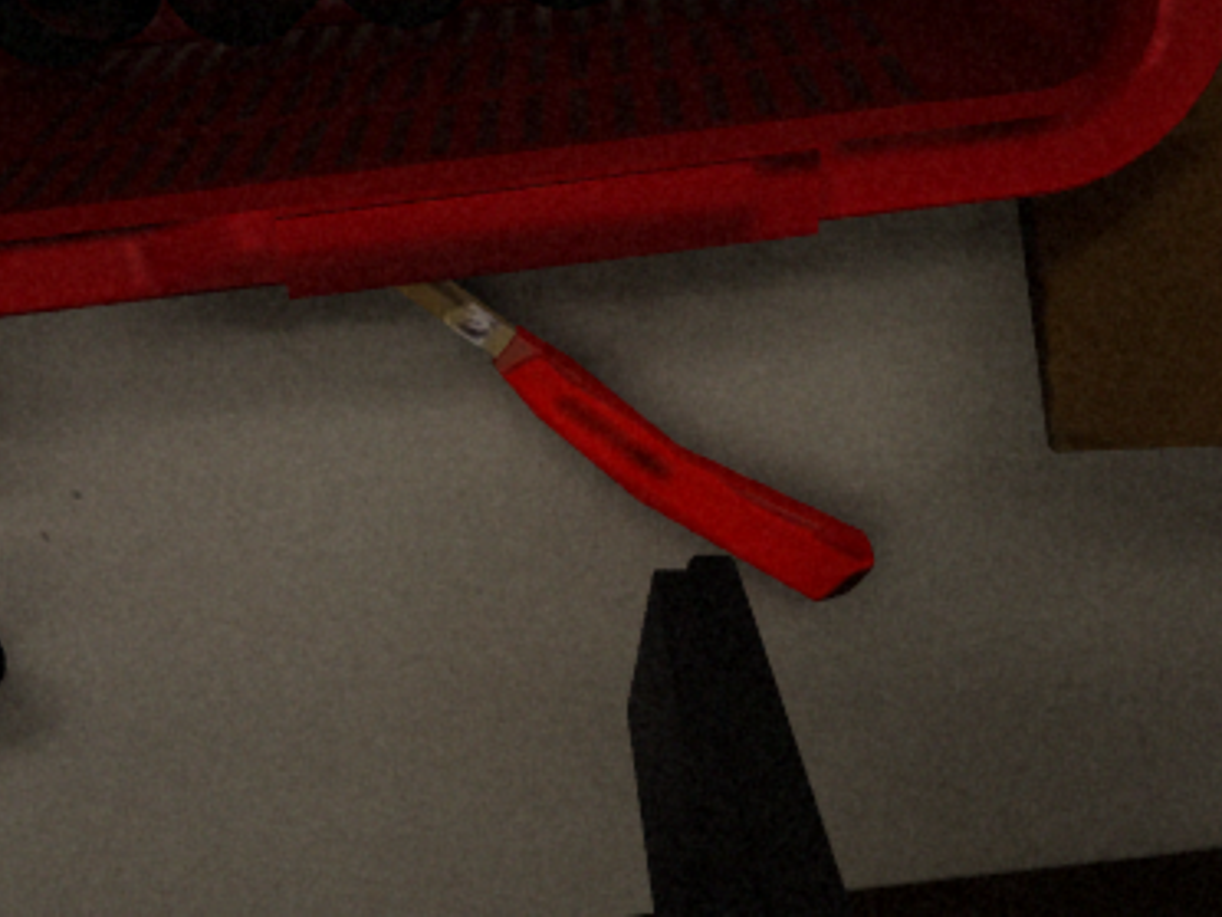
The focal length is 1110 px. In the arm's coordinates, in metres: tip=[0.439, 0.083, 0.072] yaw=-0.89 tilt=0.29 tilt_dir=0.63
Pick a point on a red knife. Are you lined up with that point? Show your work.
Red knife: pixel (806, 537)
Spot straight below the gripper: (372, 201)
Offset right in the image ≈ 0.107 m
Offset up in the image ≈ -0.083 m
Image right, in the arm's axes = (cos(yaw), sin(yaw)) = (cos(-0.89), sin(-0.89)) = (0.629, -0.777)
Image up, in the arm's axes = (-sin(yaw), cos(yaw)) = (0.777, 0.629)
Move = offset right × image right + offset up × image up = 0.107 × (0.629, -0.777) + (-0.083) × (0.777, 0.629) = (0.003, -0.135) m
New position = tip + move = (0.439, 0.083) + (0.003, -0.135) = (0.442, -0.052) m
Length of the move = √(0.003² + (-0.135)²) = 0.135 m
Lined up (within 0.02 m)? 0.135 ≥ 0.02, so no
